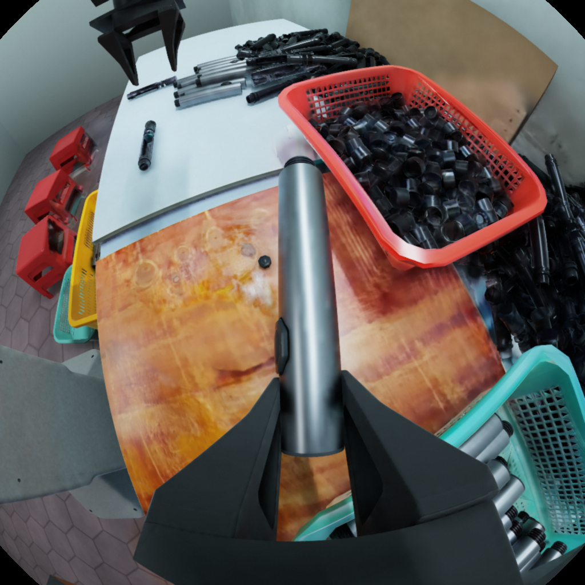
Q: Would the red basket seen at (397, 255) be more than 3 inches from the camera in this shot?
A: Yes
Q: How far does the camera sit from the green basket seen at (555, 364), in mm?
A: Approx. 148 millimetres
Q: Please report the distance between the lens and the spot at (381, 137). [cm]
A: Approx. 28.4 centimetres
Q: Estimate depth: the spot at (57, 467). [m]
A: Approx. 0.182 metres
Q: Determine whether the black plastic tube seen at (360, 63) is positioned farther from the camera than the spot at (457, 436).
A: Yes
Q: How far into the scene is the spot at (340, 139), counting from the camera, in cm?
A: Approx. 29.7 centimetres
